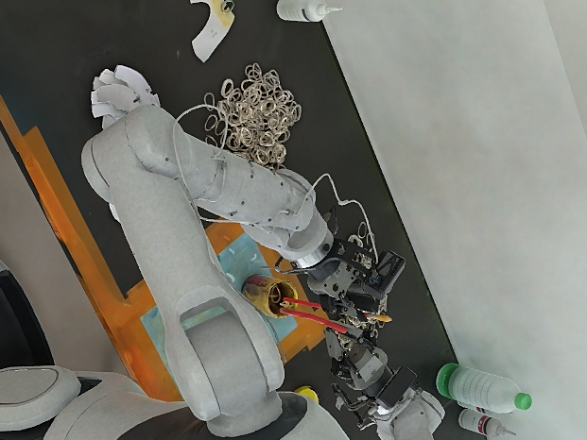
1. Does the camera see pixel (221, 39) from a shorter distance than the small squeeze bottle near (479, 424)?
yes
2. what is distance of pixel (414, 403) to the camera
In m, please. Round it.
2.3 metres
3. Pixel (458, 413) and the white glue bottle near (297, 6): which one is nearer to the camera?
the white glue bottle near (297, 6)
4. Could you estimate how far the translucent green-capped bottle near (478, 393) is from the camera, in m? Round it.
2.6 metres
5. Tell which is farther away: pixel (294, 364) or pixel (569, 69).
pixel (294, 364)
6. What's the distance between the white glue bottle near (297, 6) and pixel (569, 69), in m? Round it.
0.5 metres
